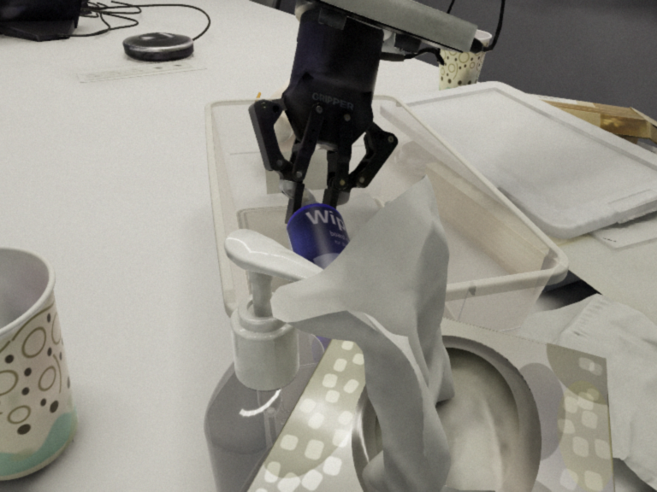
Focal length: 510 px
How far does the paper cup at <13, 428> lie from the point of view of this shot? Give it in millimeters.
Answer:
about 277 mm
Judge whether the black round speakerphone at <170, 51> lies more than 2000 mm away from the camera. True or false?
Answer:
false
Which is further off, the tissue at <399, 290> or the spot at <24, 63>?
Answer:
the spot at <24, 63>
The spot at <476, 378> — depth? Give it in millimeters.
Answer:
about 216 mm
Range to the spot at <166, 55>? Give it in millimeters.
Answer:
about 1026 mm
what is distance of the spot at <631, 305> to the camera
Give it in millimeters.
Answer:
about 367 mm
